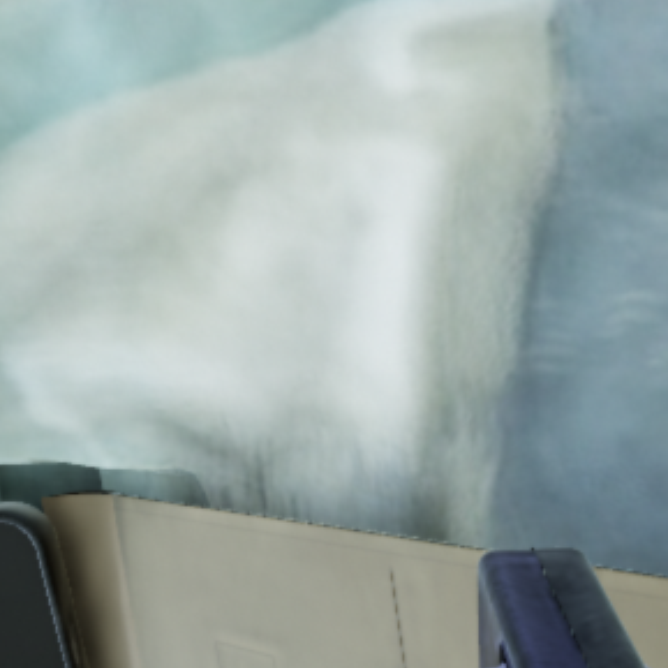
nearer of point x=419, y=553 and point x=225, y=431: point x=419, y=553
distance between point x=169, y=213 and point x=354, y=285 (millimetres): 53
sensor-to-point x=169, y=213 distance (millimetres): 370
